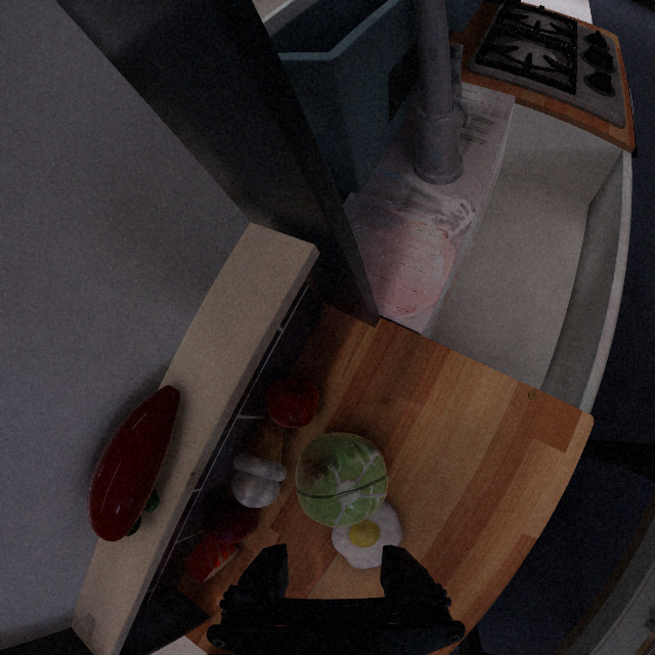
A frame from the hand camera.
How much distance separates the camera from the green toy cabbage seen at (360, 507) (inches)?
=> I'd say 7.1 in.
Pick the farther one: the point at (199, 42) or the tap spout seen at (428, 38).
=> My answer is the tap spout seen at (428, 38).
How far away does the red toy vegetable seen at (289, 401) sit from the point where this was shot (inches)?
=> That's 8.9 in.
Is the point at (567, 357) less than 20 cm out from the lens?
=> Nope.
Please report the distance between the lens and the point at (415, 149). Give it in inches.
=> About 11.8 in from the camera.
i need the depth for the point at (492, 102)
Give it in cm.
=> Its depth is about 29.3 cm.
